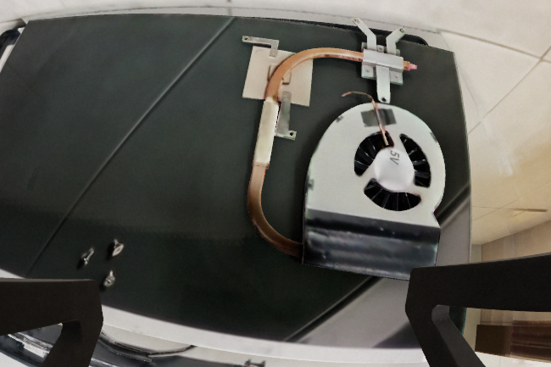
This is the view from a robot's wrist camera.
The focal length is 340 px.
How far left or right should I steer the arm to line up with the cooling fan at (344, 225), in cm?
The off-center distance of the cooling fan from the gripper centerline is 4.3 cm right.
left or right to line up w/ the surface at (366, 331)?
To reach the surface at (366, 331), the hand has to go right.
Which way should you move, and how far in each direction, so you point directly at the surface at (368, 114), in cm?
Aligning the claw with the surface at (368, 114) in the gripper's frame takes 6.2 cm right and 5.8 cm up.
Operator here: in the gripper camera, should I jog up or down to aim at the surface at (366, 331)?
Pointing the TCP at the surface at (366, 331) means moving it in the image down.
What advance is still needed to bring the fingertips level with the cooling fan, in cm?
The forward offset of the cooling fan from the gripper's fingertips along the approach axis is 6.0 cm.
